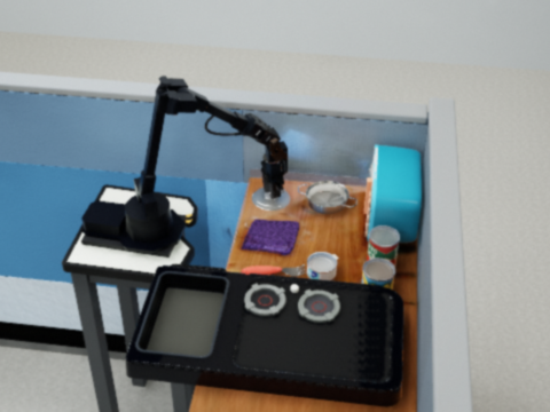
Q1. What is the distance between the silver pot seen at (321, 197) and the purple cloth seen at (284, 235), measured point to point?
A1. about 17 cm

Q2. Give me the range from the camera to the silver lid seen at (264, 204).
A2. about 201 cm

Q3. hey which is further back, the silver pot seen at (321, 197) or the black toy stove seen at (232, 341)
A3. the silver pot

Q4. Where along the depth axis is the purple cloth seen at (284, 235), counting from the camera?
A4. about 193 cm

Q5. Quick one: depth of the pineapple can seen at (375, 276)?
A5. about 176 cm

